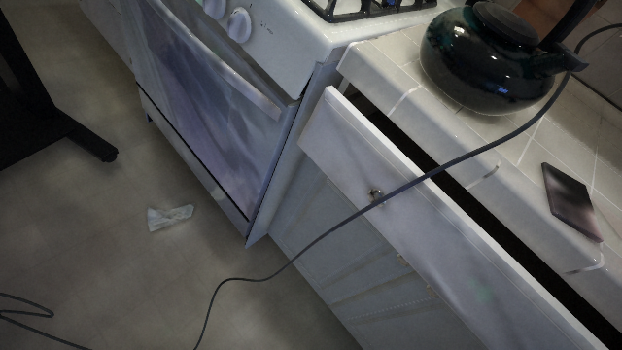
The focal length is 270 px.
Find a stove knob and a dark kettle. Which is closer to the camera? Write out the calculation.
Stove knob: at (244, 25), depth ≈ 45.7 cm
Dark kettle: at (498, 42), depth ≈ 36.1 cm
Depths: 36.1 < 45.7
Answer: dark kettle
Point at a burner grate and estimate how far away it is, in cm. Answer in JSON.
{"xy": [387, 4], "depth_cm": 55.0}
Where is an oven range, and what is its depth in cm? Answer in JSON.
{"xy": [200, 168], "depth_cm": 96.3}
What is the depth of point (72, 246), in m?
0.921
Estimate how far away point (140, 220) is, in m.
1.033
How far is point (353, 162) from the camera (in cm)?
44.4
